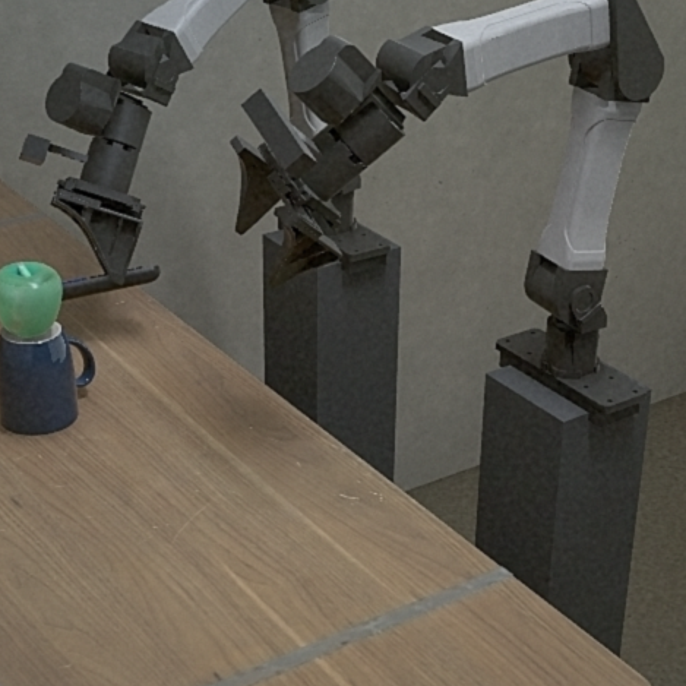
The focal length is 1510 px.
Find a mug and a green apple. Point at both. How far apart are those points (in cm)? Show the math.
Mug: at (32, 410), depth ≈ 158.6 cm
Green apple: at (32, 294), depth ≈ 153.4 cm
Difference in the image plane ≈ 12.0 cm
Depth difference = 158.6 - 153.4 = 5.2 cm
Distance = sqrt(difference in the image plane^2 + depth difference^2) = sqrt(12.0^2 + 5.2^2) = 13.1 cm
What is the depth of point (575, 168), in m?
1.644
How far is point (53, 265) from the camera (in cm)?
198.8
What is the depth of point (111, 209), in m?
1.748
